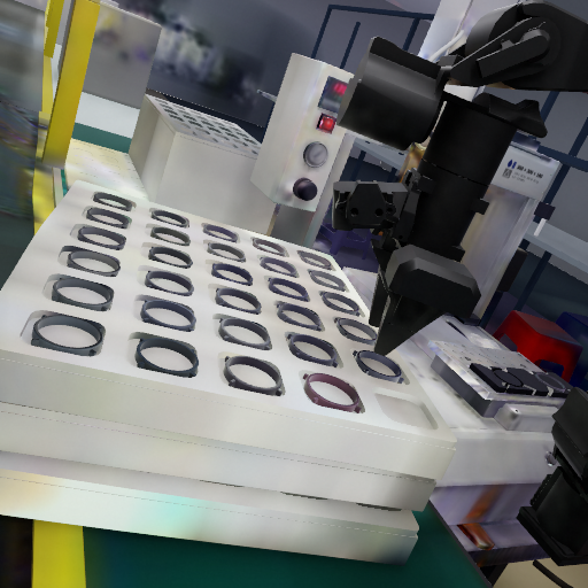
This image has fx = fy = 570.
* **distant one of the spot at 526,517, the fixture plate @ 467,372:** The fixture plate @ 467,372
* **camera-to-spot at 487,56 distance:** 38.1 centimeters
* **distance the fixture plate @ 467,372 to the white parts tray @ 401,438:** 39.5 centimeters
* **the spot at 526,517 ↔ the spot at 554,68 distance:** 43.6 centimeters
